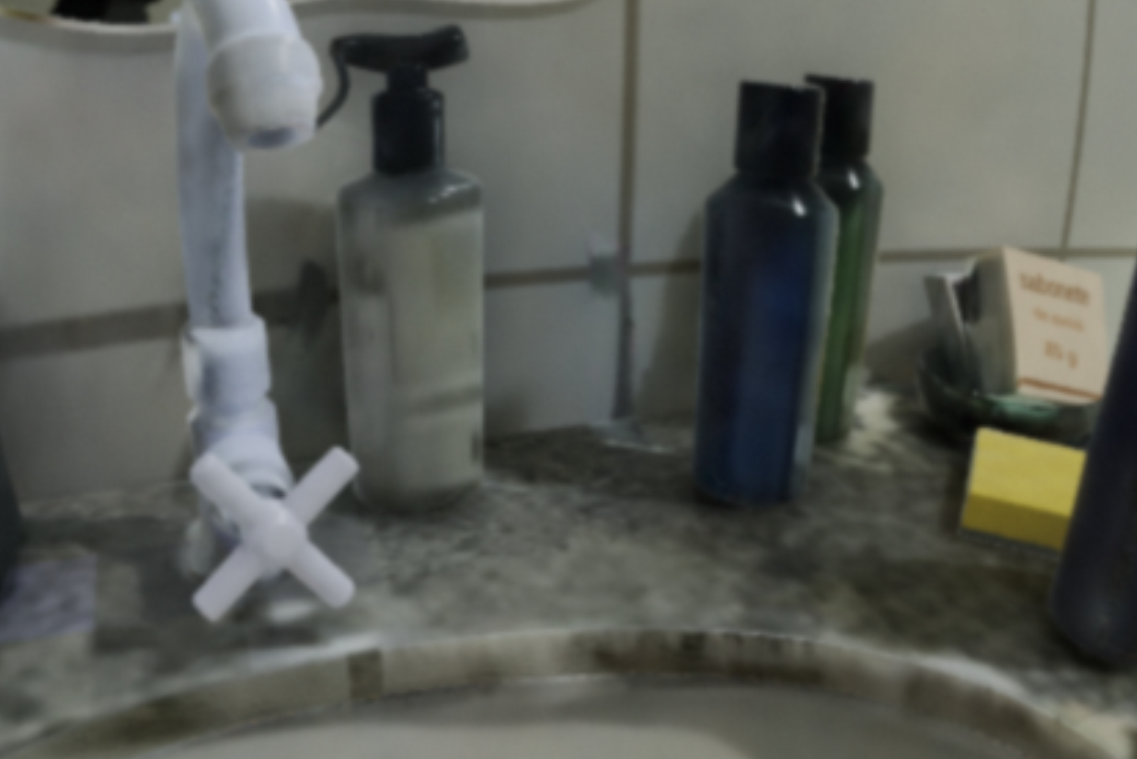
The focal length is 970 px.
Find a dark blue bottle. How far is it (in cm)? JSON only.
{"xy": [1124, 514], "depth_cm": 24.6}
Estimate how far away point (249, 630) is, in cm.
29.0
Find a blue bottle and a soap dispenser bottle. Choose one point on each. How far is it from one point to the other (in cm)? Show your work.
Blue bottle: at (787, 238), depth ≈ 30.9 cm
Soap dispenser bottle: at (429, 379), depth ≈ 32.7 cm
Gap across the image ≈ 12.9 cm
Depth gap = 32.7 − 30.9 = 1.8 cm
Total distance = √(gap across the image² + depth gap²) = √(12.9² + 1.8²) = 13.0 cm
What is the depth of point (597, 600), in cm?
30.6
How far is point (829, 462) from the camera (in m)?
0.395
